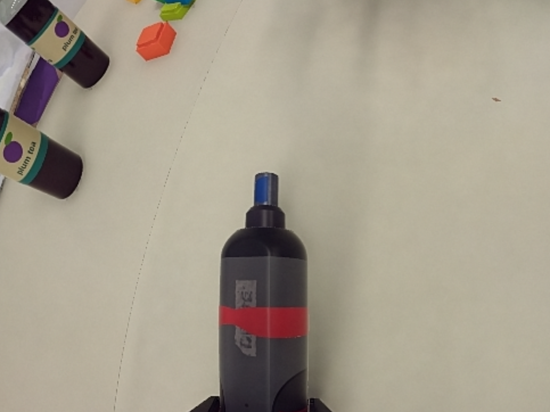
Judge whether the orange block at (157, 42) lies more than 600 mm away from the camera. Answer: nope
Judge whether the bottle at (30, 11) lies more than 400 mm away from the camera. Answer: nope
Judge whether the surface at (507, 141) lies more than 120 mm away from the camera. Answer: yep
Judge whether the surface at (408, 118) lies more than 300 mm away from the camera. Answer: nope
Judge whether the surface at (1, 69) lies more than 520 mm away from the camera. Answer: nope
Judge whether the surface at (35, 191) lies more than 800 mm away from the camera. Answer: nope
